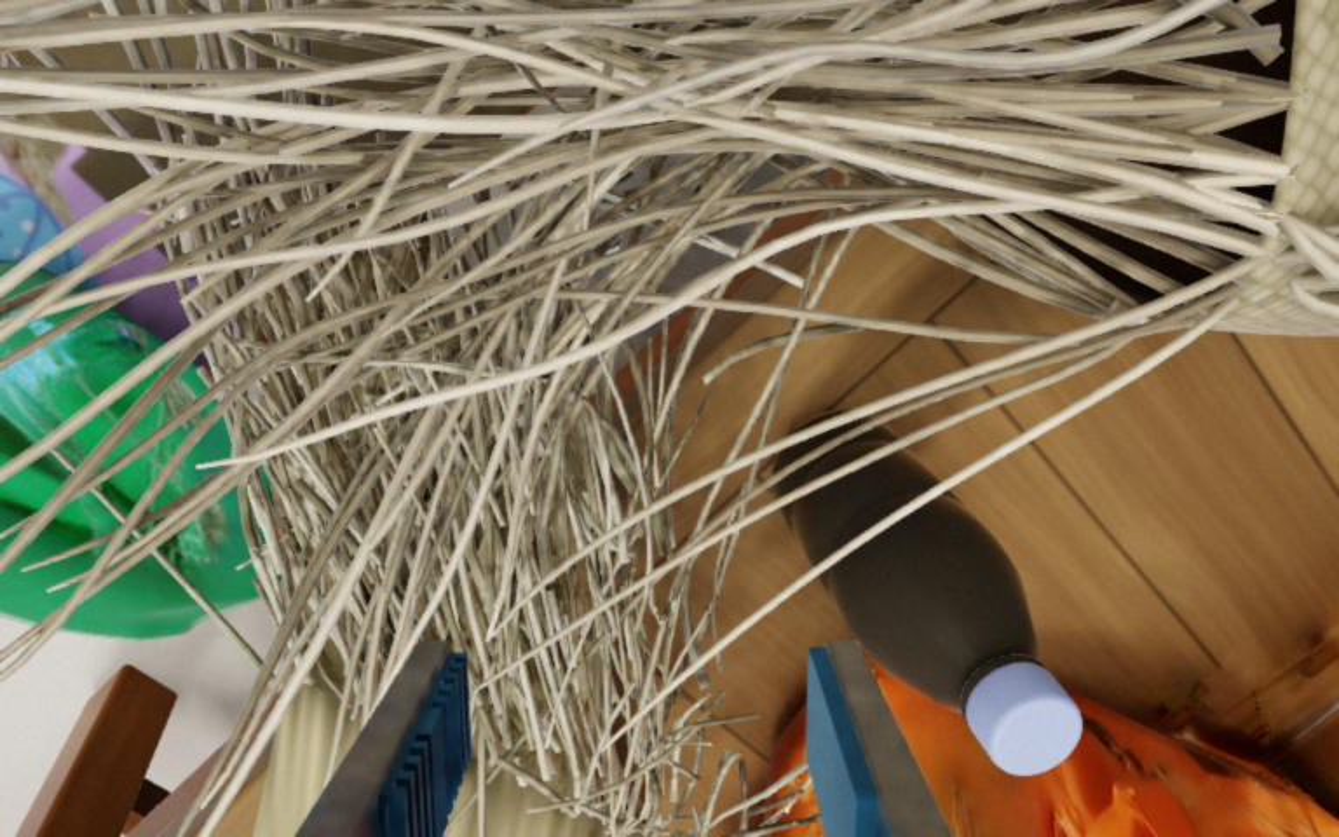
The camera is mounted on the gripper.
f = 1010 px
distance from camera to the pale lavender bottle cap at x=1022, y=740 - 32.9 centimetres
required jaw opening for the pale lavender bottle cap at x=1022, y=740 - 3.2 centimetres
